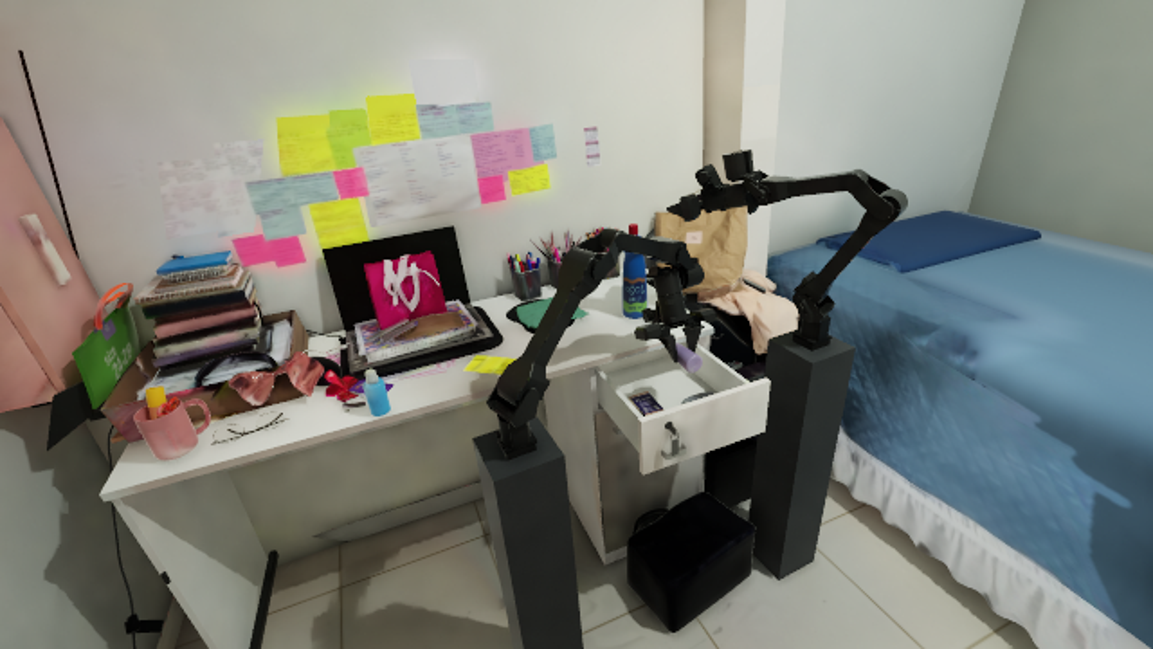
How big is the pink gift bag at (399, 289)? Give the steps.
Physical size ≈ 17.7 cm
Endpoints: (371, 297), (439, 280)
Apparent size = √((439 - 371)² + (297 - 280)²) = 70 px
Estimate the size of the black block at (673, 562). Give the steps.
Physical size ≈ 37.1 cm
Endpoints: (634, 593), (736, 513)
Apparent size = √((736 - 634)² + (593 - 513)²) = 130 px
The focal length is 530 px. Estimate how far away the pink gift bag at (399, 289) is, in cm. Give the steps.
Depth = focal length × physical size / apparent size = 530 × 17.7 / 70 = 134.0 cm
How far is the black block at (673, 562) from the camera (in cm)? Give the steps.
Depth = focal length × physical size / apparent size = 530 × 37.1 / 130 = 151.3 cm
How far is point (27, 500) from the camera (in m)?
1.124
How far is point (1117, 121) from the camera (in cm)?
176.5
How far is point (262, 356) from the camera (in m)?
1.271
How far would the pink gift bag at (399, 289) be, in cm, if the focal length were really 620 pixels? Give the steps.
Depth = focal length × physical size / apparent size = 620 × 17.7 / 70 = 156.8 cm
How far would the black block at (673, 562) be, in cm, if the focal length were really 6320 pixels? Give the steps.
Depth = focal length × physical size / apparent size = 6320 × 37.1 / 130 = 1803.6 cm
